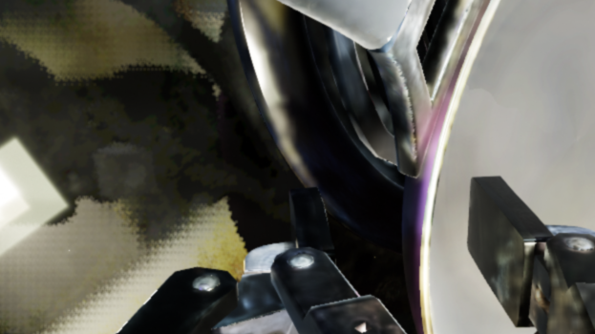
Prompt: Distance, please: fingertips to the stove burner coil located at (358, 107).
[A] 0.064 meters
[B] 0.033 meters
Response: [B] 0.033 meters

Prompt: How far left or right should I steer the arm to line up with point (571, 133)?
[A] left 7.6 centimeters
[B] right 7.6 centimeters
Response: [B] right 7.6 centimeters

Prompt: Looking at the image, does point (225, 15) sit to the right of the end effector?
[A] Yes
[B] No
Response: [B] No

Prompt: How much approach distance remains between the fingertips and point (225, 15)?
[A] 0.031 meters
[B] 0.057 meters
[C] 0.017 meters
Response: [C] 0.017 meters

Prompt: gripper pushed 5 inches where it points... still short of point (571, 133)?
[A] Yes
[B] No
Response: [B] No

